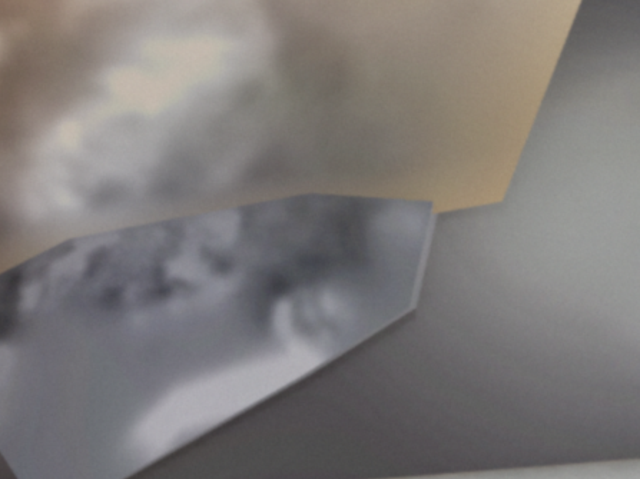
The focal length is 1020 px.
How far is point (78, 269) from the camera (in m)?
0.62
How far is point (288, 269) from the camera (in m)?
0.62
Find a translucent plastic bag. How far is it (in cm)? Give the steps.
Location: (116, 362)
Endpoints: (163, 220), (249, 409)
Size in pixels = sqrt((249 - 163)**2 + (409 - 220)**2) = 208 px
Real size ~ 12.5 cm
Distance = focal length * real size / size in pixels = 1020 * 12.5 / 208 = 61.3 cm
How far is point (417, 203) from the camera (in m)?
0.66
